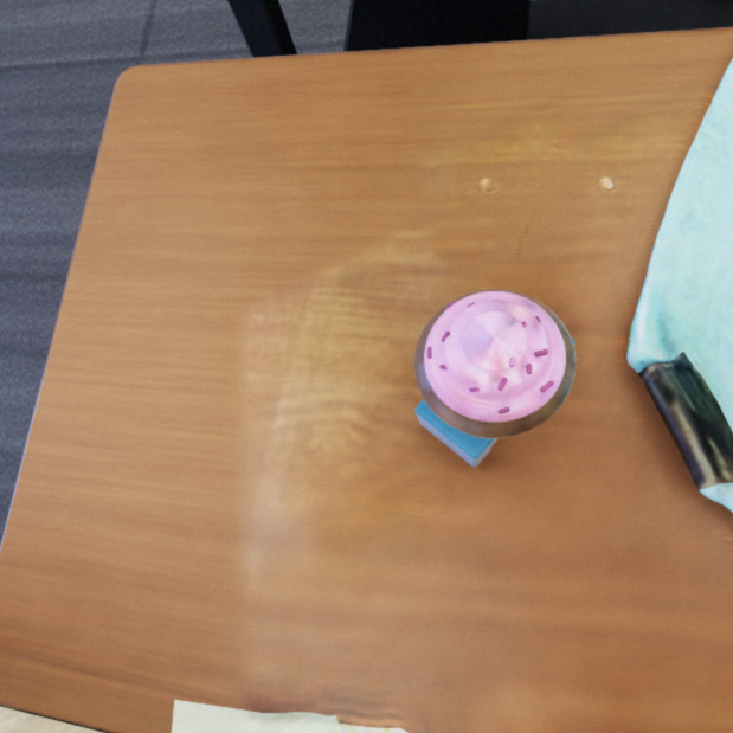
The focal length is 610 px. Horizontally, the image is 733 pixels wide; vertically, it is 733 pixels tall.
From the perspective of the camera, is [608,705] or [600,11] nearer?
[608,705]

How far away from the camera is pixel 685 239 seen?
27.3cm

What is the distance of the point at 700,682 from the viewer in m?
0.230

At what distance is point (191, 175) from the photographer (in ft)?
1.074

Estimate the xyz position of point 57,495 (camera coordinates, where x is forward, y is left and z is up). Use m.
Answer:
(0.288, 0.153, -0.064)

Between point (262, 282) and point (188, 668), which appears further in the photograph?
point (262, 282)

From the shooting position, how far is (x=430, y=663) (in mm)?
244

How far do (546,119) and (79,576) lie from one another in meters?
0.308

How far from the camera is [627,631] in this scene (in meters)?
0.237

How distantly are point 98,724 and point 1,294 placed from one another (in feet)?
3.762

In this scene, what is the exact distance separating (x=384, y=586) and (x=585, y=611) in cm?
7.8

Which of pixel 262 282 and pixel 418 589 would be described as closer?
pixel 418 589

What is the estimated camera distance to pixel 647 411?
0.849 feet

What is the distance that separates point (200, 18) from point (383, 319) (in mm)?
1272

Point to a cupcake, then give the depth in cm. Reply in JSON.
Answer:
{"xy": [494, 352], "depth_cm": 19.3}

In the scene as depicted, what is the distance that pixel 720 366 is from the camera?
0.256 m

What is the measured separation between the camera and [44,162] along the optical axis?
4.096ft

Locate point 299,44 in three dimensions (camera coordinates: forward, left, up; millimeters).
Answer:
(1221, 138, 631)
